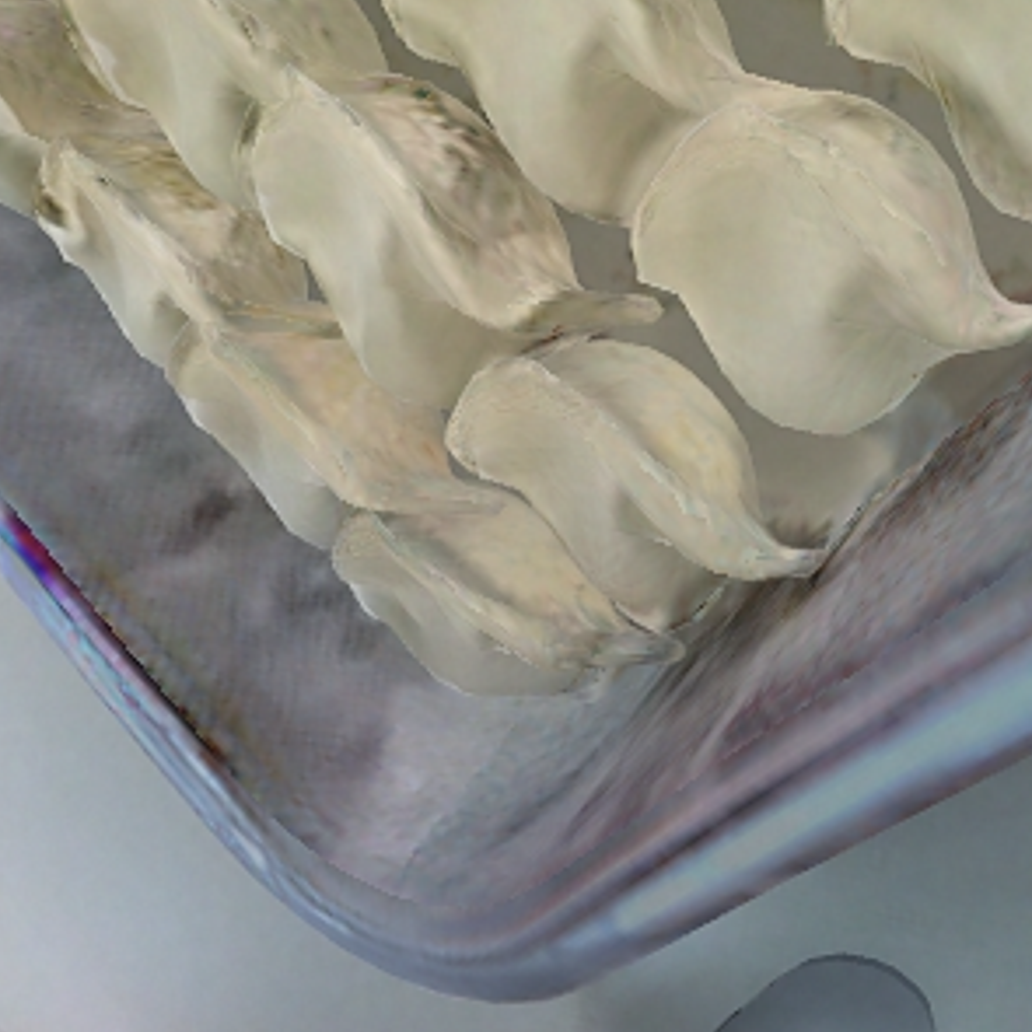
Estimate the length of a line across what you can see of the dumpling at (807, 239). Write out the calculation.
Actual size ≈ 3.0 cm
Edges: (699, 124), (927, 367)
Size in the image = √((927 − 699)² + (367 − 124)²) = 333 px
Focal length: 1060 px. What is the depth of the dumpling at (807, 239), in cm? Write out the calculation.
Depth = focal length × actual size ÷ size in the image = 1060 × 3.0 ÷ 333 = 9.5 cm
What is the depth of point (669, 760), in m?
0.107
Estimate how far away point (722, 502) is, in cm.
10.9
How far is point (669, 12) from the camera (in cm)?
9.1
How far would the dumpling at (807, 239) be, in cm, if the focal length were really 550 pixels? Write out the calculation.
Depth = focal length × actual size ÷ size in the image = 550 × 3.0 ÷ 333 = 5.0 cm
